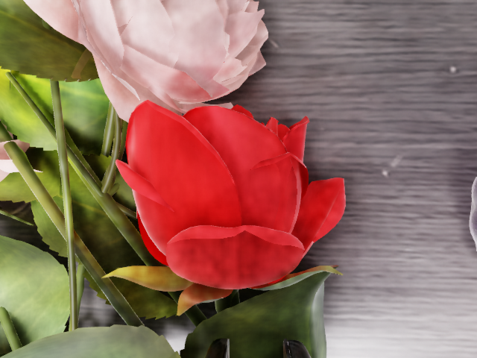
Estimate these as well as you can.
how much left or right till im lined up with the spot at <329, 180>
2.5 cm right
Vertical offset of the spot at <329, 180> w.r.t. gripper axis, gripper frame.
4.4 cm up
According to the camera on the gripper, do we move up or down to point at the spot at <437, 109>?
Up
